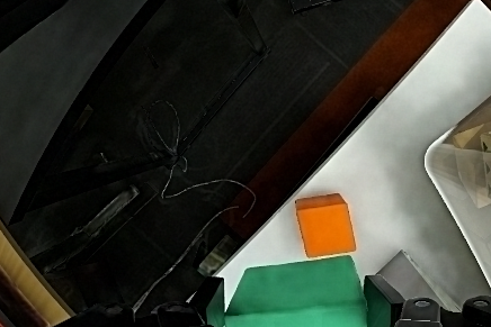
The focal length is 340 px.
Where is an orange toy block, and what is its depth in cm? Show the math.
Location: (323, 233)
Endpoints: (300, 230), (350, 220)
Size in the image = sqrt((350 - 300)**2 + (230 - 220)**2) = 51 px
Physical size ~ 5.3 cm
Depth = focal length * physical size / size in the image = 340 * 5.3 / 51 = 35.3 cm
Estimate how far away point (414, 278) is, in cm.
33.5
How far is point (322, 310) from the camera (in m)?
0.126
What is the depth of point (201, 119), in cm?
105.8
